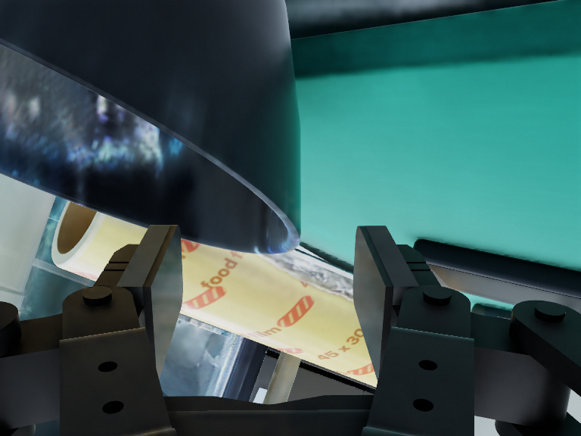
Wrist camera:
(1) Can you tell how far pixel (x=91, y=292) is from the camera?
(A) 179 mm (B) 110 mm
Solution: B
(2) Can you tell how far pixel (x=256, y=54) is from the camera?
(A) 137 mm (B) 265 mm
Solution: A
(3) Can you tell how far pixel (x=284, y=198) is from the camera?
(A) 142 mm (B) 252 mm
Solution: A
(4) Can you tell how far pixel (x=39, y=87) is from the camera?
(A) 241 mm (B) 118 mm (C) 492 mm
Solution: A
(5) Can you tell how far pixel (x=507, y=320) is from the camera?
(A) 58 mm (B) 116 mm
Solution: B
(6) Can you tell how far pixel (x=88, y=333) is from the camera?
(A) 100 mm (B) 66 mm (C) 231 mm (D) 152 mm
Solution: A
